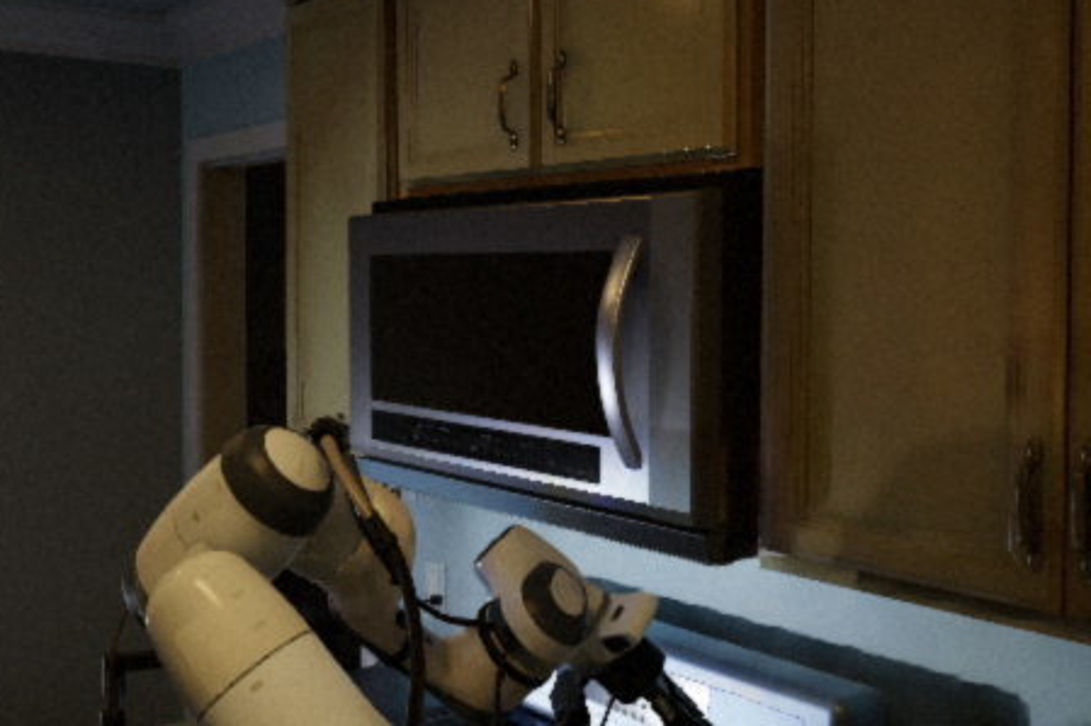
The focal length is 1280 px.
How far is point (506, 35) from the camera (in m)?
1.845
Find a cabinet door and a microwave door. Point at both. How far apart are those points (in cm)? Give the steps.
Cabinet door: pixel (912, 295), depth: about 130.4 cm
Microwave door: pixel (472, 387), depth: about 177.6 cm
Gap in the image plane: about 46.2 cm
Depth gap = 177.6 - 130.4 = 47.2 cm
Total distance = sqrt(gap in the image plane^2 + depth gap^2) = sqrt(46.2^2 + 47.2^2) = 66.0 cm
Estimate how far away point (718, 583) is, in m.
1.962
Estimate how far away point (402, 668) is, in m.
1.299
